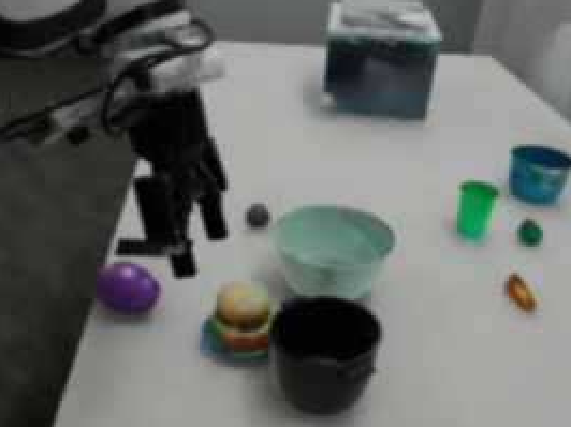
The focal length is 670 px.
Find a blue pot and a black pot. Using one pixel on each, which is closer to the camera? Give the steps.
Blue pot: pixel (526, 181), depth ≈ 116.9 cm
Black pot: pixel (318, 370), depth ≈ 65.9 cm
Depths: 65.9 < 116.9
Closer to the camera: black pot
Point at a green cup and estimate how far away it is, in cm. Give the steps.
Location: (469, 224)
Edge pixels: (473, 237), (479, 182)
Size in pixels = √((479 − 473)² + (237 − 182)²) = 55 px
Actual size ≈ 9.0 cm
Depth = focal length × actual size / size in pixels = 670 × 9.0 / 55 = 109.6 cm
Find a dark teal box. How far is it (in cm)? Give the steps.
Location: (374, 91)
Edge pixels: (326, 55), (435, 66)
Size in pixels = √((435 − 326)² + (66 − 55)²) = 110 px
Actual size ≈ 23.5 cm
Depth = focal length × actual size / size in pixels = 670 × 23.5 / 110 = 143.1 cm
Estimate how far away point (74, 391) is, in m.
0.712
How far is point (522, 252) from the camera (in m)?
1.039
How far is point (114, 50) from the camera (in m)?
0.567
